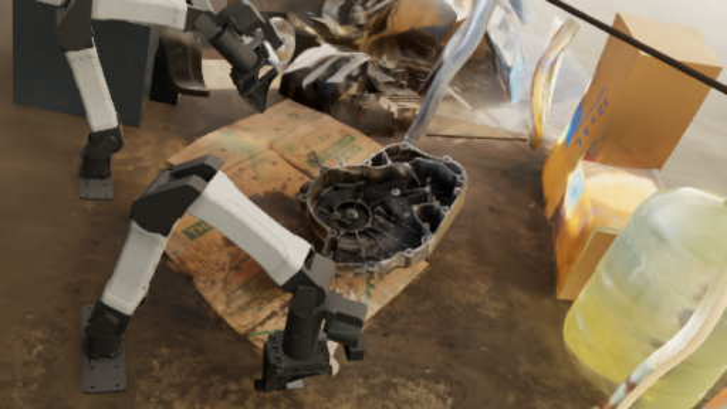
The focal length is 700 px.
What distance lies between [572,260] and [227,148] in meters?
0.907

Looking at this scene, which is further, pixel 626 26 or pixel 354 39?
pixel 354 39

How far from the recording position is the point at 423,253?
1555mm

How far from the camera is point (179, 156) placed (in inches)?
68.85

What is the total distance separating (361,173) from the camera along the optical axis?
5.538ft

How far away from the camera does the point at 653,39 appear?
73.50 inches

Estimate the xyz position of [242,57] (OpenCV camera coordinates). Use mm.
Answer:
(-263, -319, 1528)

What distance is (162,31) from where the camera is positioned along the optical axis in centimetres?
191.5

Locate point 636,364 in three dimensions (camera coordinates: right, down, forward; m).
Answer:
(0.559, 0.327, 1.440)

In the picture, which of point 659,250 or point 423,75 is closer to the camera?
point 659,250

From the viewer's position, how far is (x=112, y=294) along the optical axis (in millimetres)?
1136

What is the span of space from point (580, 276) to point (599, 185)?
0.829ft

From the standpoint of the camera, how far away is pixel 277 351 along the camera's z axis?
3.787ft

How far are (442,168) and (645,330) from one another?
572 millimetres

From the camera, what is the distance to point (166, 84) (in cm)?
191.3

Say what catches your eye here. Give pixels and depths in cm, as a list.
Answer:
- blue-grey metal tube (473,34): 191.5 cm
- metal engine crankcase (362,237): 163.7 cm

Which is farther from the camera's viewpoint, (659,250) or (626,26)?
(626,26)

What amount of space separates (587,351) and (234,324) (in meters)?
0.753
